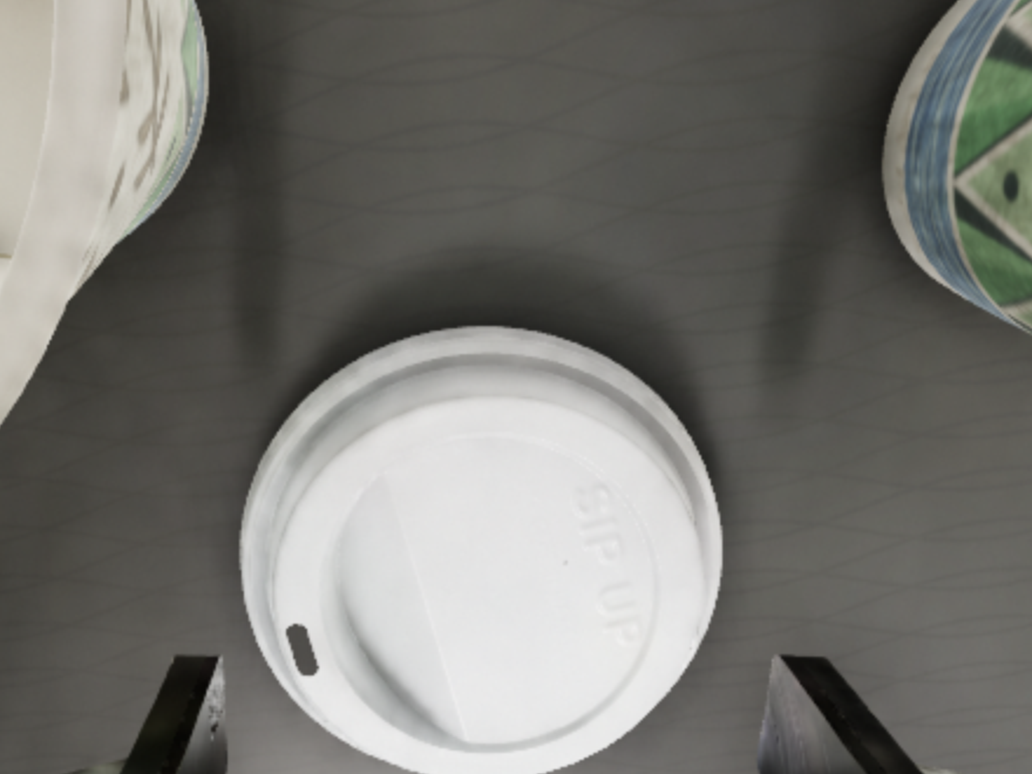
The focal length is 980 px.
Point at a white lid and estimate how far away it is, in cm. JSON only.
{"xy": [505, 634], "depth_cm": 17.6}
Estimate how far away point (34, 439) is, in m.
0.181
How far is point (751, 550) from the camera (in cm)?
18.8
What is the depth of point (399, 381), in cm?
17.1
